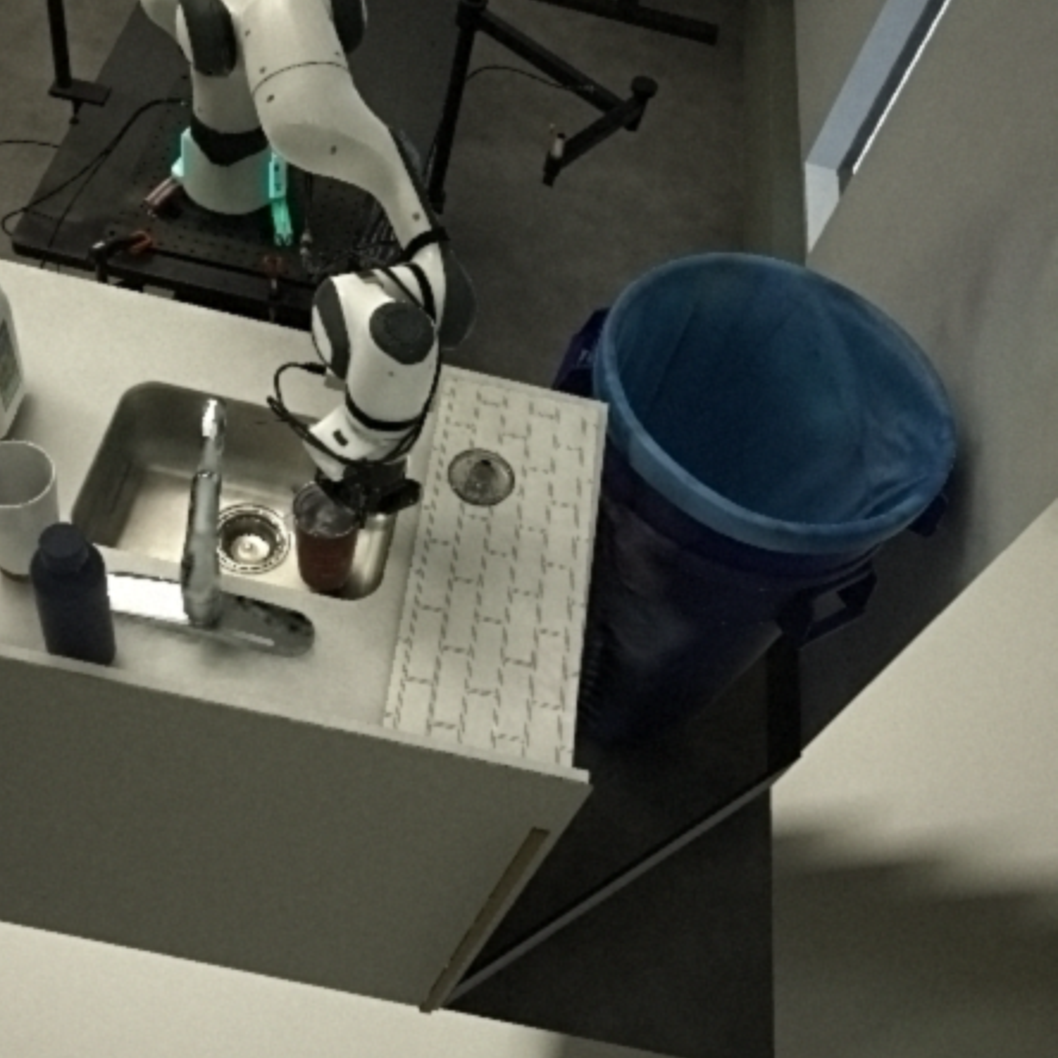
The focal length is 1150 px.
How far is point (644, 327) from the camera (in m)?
1.908
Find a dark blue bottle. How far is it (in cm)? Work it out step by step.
Position in the image: (60, 596)
Opposite edges: (38, 612), (109, 602)
Size in the image = √((109 − 38)² + (612 − 602)²) = 72 px
Physical size ≈ 6.8 cm
Depth = focal length × physical size / size in the image = 1150 × 6.8 / 72 = 108.6 cm
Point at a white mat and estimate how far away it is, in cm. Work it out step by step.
Position in the image: (480, 644)
Opposite edges: (412, 554), (585, 585)
Size in the image = √((585 − 412)² + (585 − 554)²) = 176 px
Physical size ≈ 22.0 cm
Depth = focal length × physical size / size in the image = 1150 × 22.0 / 176 = 143.8 cm
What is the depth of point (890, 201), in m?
2.401
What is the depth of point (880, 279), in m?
2.355
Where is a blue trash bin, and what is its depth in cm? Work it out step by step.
Position in the image: (785, 377)
Opposite edges: (742, 252), (769, 643)
Size in the image = √((769 − 742)² + (643 − 252)²) = 392 px
Physical size ≈ 65.2 cm
Depth = focal length × physical size / size in the image = 1150 × 65.2 / 392 = 191.3 cm
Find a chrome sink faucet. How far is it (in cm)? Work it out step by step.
Position in the image: (203, 518)
Opposite edges: (200, 470), (200, 602)
Size in the image = 602 − 470 = 132 px
Physical size ≈ 14.4 cm
Depth = focal length × physical size / size in the image = 1150 × 14.4 / 132 = 125.5 cm
